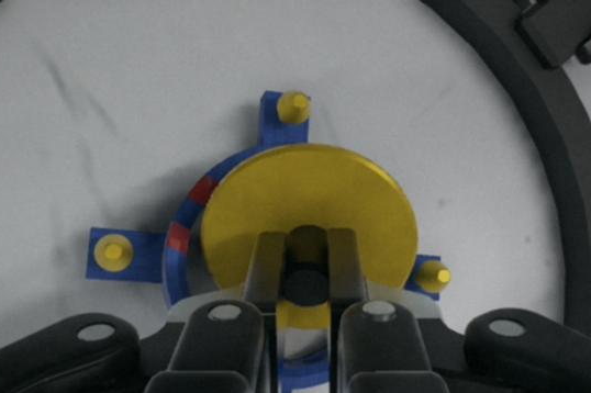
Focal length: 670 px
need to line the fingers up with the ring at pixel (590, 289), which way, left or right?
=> right
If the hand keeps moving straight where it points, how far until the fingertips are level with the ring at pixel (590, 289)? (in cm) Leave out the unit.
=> 5.1
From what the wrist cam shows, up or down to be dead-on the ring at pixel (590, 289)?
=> down
